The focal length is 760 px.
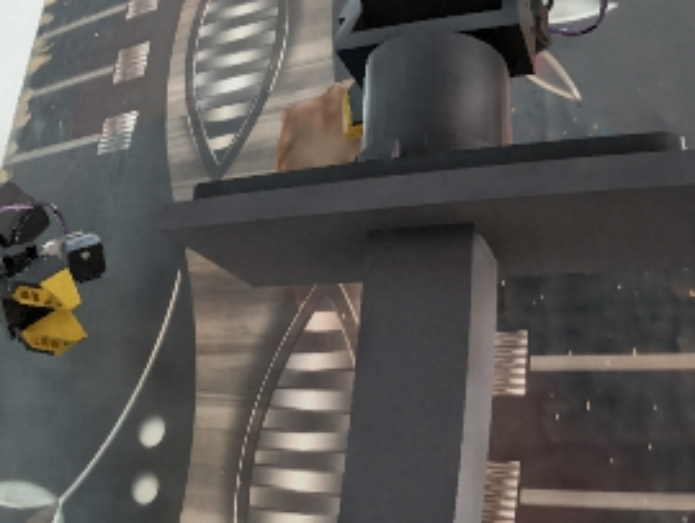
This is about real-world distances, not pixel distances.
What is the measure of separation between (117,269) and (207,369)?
0.676ft

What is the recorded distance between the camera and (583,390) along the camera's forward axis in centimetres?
65.9

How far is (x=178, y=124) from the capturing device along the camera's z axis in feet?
3.189

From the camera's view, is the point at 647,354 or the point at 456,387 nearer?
the point at 456,387

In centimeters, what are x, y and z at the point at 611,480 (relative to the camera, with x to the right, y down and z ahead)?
(23.6, 18.3, 62.1)

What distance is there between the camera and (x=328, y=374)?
0.766 metres

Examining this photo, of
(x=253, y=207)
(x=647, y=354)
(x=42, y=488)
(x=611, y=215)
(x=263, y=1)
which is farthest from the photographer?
(x=263, y=1)

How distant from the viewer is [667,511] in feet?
1.942

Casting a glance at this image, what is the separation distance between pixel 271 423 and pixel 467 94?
0.551 metres

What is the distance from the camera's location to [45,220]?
80.4 cm

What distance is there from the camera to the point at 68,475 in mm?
856

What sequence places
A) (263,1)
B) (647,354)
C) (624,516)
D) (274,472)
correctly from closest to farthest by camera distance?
(624,516) < (647,354) < (274,472) < (263,1)

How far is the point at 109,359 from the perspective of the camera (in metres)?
0.890

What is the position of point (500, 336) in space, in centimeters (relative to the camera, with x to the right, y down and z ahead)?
(14.5, 6.8, 70.8)

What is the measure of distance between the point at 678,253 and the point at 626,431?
1.300 feet

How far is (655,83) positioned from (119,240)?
66.7 cm

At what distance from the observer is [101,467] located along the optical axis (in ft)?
2.756

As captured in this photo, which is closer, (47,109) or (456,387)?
(456,387)

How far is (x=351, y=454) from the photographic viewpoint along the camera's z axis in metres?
0.262

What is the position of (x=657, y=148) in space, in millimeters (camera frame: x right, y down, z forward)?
(105, -38, 240)

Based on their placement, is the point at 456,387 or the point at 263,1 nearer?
the point at 456,387

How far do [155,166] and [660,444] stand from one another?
2.261 feet

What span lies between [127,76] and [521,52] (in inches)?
33.57
